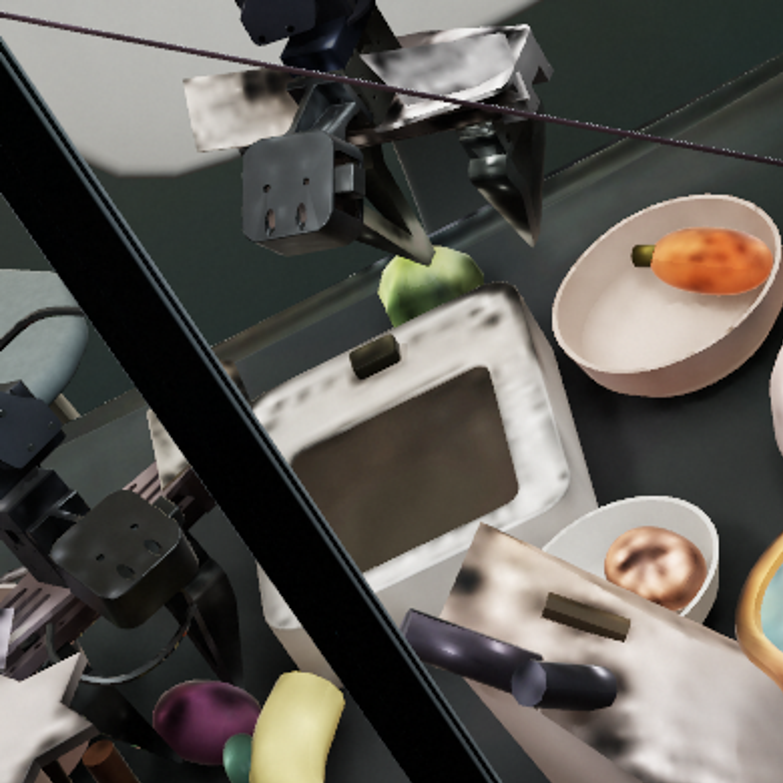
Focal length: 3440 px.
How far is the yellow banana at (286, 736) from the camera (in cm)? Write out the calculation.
Physical span ≈ 3.6 cm
Edges: (252, 736), (332, 736)
Span in the image = 332 - 252 = 80 px
Distance from the camera = focal length * physical span / span in the image = 3440 * 3.6 / 80 = 154.8 cm
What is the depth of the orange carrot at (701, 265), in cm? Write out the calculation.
Physical span ≈ 3.4 cm
Edges: (701, 227), (701, 295)
Span in the image = 295 - 227 = 68 px
Distance from the camera = focal length * physical span / span in the image = 3440 * 3.4 / 68 = 172.0 cm
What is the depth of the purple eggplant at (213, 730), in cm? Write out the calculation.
Physical span ≈ 3.9 cm
Edges: (196, 762), (238, 688)
Span in the image = sqrt((238 - 196)^2 + (762 - 688)^2) = 85 px
Distance from the camera = focal length * physical span / span in the image = 3440 * 3.9 / 85 = 157.8 cm
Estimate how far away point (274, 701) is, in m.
1.558
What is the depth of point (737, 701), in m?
1.405
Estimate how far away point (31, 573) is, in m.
1.554
